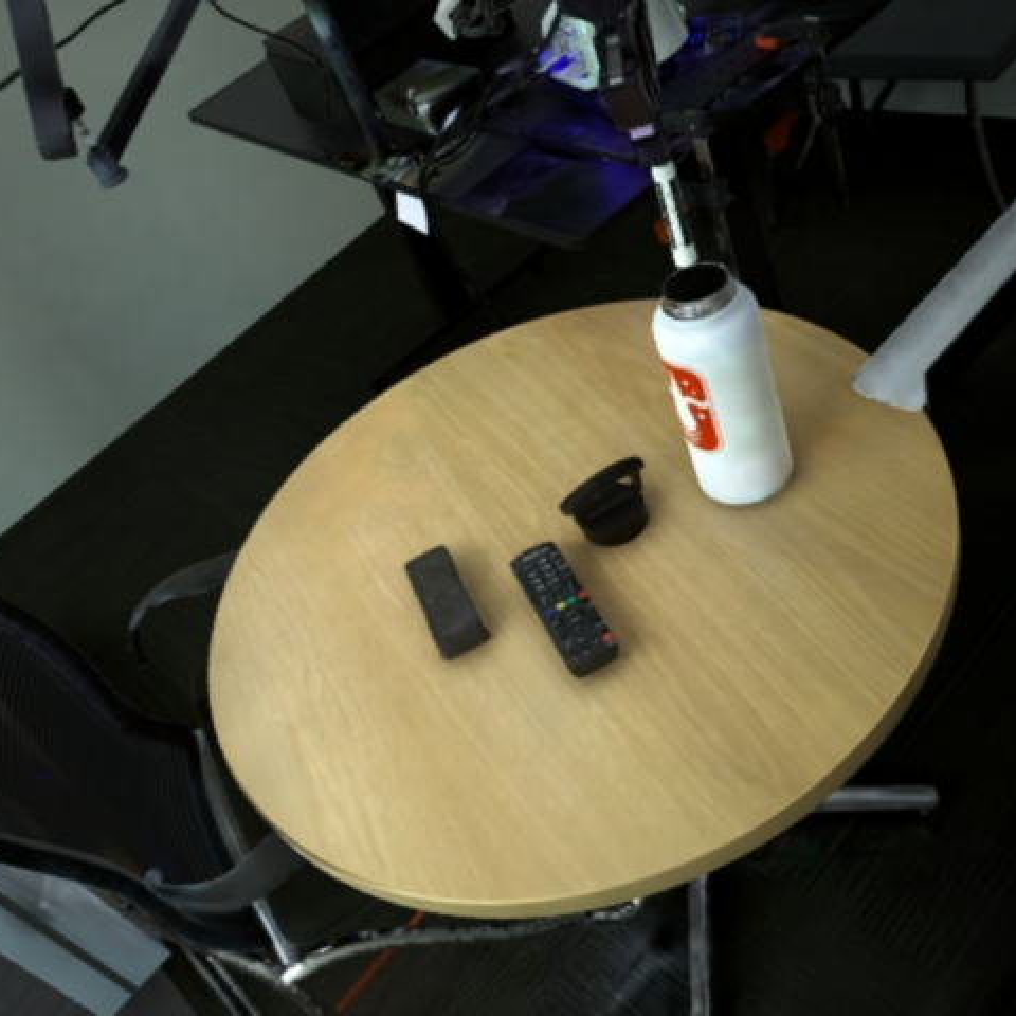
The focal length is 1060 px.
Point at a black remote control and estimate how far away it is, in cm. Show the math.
Location: (578, 650)
Opposite edges: (541, 622), (588, 595)
Apparent size = sqrt((588 - 541)^2 + (622 - 595)^2) = 54 px
Actual size ≈ 4.9 cm
Depth = focal length * actual size / apparent size = 1060 * 4.9 / 54 = 96.2 cm
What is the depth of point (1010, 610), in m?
1.572
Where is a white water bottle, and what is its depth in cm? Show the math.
Location: (724, 371)
Opposite edges: (673, 395), (772, 370)
Apparent size = sqrt((772 - 673)^2 + (395 - 370)^2) = 102 px
Actual size ≈ 8.8 cm
Depth = focal length * actual size / apparent size = 1060 * 8.8 / 102 = 91.5 cm
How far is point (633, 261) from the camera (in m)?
2.573
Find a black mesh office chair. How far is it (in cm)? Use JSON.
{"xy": [83, 769], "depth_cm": 123.2}
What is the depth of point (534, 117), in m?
1.467
